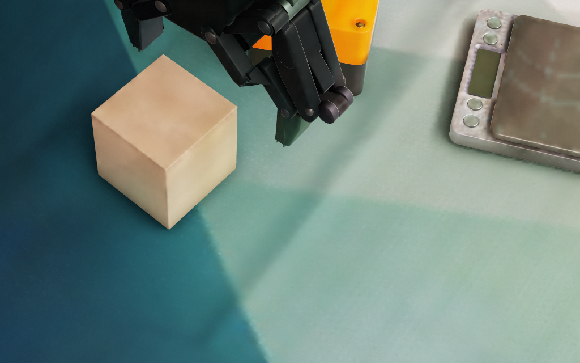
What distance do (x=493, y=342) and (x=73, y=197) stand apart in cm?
26.1

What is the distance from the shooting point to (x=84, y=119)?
2.909 ft

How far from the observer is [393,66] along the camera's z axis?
0.92 meters

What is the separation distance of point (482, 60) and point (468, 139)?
63 mm

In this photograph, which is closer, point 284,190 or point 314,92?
point 314,92

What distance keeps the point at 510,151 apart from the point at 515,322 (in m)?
0.11

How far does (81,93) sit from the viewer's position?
89.8cm

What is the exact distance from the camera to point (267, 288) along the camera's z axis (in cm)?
82.4

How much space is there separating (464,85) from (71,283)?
10.74 inches

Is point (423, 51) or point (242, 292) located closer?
point (242, 292)

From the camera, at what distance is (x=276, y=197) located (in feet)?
2.82

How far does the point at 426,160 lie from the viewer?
881 mm

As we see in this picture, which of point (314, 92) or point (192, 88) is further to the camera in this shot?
point (192, 88)

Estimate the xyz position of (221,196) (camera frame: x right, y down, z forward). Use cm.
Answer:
(-4.1, 0.9, 85.9)

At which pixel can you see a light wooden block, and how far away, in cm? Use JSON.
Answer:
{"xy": [173, 162], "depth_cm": 79.6}

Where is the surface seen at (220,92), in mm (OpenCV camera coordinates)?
(-44, -56, 904)

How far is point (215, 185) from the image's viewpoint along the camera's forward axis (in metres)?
0.86

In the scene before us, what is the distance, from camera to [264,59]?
2.371 feet
